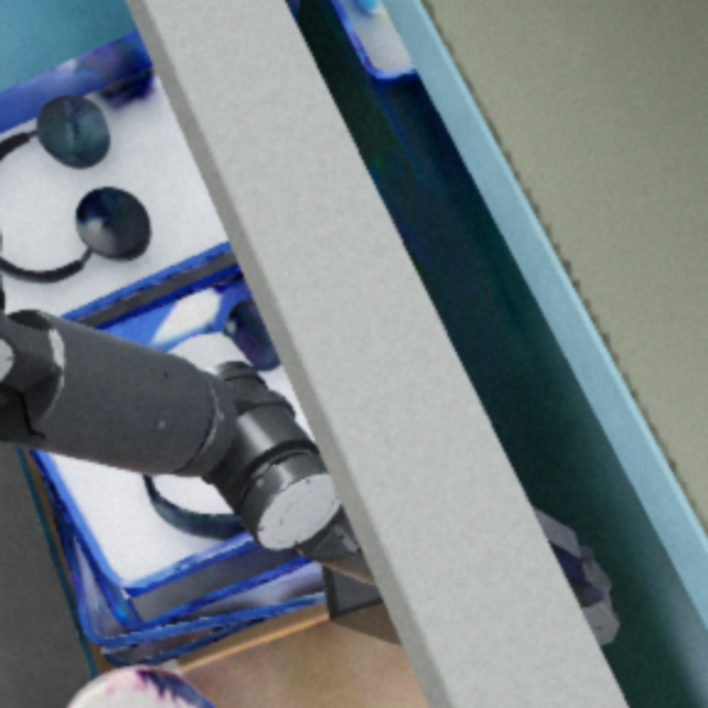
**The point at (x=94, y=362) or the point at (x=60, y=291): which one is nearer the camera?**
the point at (x=94, y=362)

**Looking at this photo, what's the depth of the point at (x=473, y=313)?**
5.1ft

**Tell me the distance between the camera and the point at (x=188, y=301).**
4.5ft

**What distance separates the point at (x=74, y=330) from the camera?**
2.6ft

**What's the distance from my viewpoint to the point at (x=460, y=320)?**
5.1ft

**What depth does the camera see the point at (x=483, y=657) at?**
1.6ft

